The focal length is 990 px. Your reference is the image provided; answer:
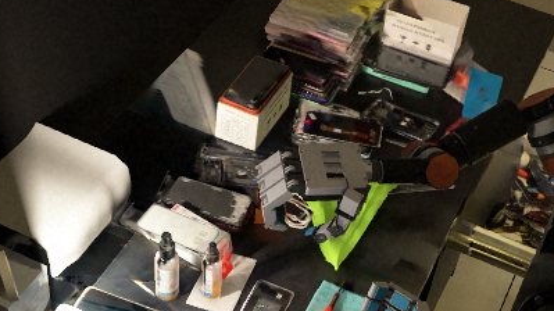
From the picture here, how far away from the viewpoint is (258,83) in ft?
6.655

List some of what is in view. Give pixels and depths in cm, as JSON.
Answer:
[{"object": "white paper", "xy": [224, 301], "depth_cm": 174.0}, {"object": "plastic-wrapped package", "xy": [325, 2], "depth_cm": 226.6}]

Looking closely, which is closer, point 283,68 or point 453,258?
point 283,68

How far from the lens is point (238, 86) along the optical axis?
6.614 ft

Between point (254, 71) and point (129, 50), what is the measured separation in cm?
25.7

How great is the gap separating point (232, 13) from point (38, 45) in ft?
2.522

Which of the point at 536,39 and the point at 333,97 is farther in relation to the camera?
the point at 536,39

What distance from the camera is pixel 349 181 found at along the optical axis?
1.720 metres

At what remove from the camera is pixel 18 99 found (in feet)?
5.562

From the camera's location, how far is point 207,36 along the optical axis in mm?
2304

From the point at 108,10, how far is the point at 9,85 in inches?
11.61

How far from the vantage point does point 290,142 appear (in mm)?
2065

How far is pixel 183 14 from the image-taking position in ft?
7.157

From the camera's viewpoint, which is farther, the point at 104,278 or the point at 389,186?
the point at 389,186

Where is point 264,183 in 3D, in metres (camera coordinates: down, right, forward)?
(0.050, -0.022, 1.752)

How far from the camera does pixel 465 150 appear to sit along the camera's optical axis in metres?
1.827

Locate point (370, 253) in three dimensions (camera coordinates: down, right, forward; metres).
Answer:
(0.185, 0.175, 1.858)

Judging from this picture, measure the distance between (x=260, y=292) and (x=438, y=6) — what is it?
0.874 m
